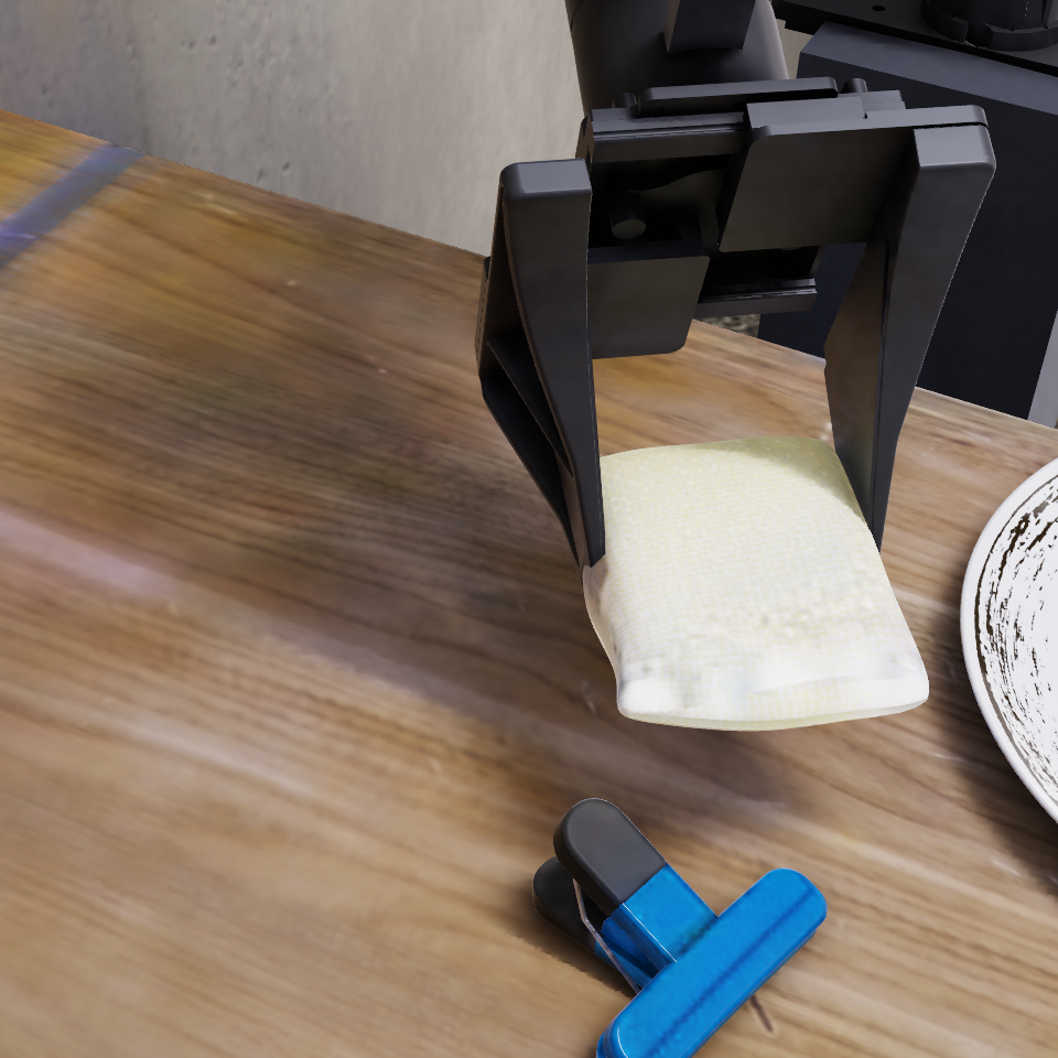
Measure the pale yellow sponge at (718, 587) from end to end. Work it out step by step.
True span ≈ 8.0 cm
Opposite edges: (586, 604), (883, 567)
Span in the image = √((883 - 586)² + (604 - 567)²) = 299 px
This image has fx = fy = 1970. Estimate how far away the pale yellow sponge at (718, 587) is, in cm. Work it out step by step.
Distance = focal length × true span / span in the image = 1970 × 8.0 / 299 = 52.7 cm
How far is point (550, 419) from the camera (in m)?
0.536
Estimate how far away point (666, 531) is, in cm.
53.0
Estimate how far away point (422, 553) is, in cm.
62.9
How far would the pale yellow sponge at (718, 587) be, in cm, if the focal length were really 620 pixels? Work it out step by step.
Distance = focal length × true span / span in the image = 620 × 8.0 / 299 = 16.6 cm
